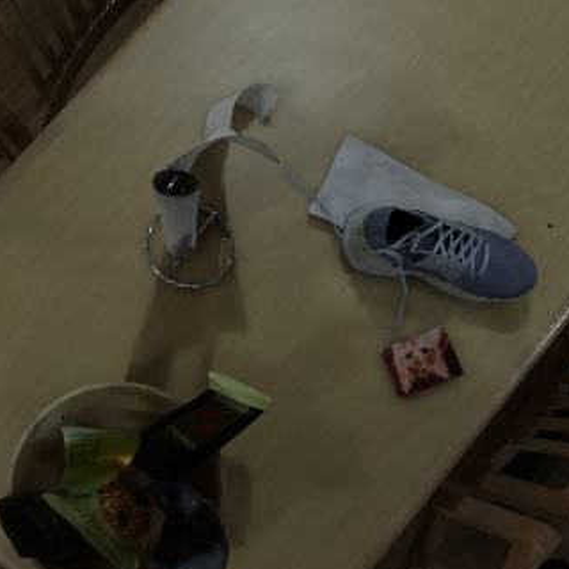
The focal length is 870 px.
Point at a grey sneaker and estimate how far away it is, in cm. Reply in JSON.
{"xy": [502, 269], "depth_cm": 117.8}
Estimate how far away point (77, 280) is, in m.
1.216
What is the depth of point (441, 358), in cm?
122.4
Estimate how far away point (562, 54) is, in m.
1.297
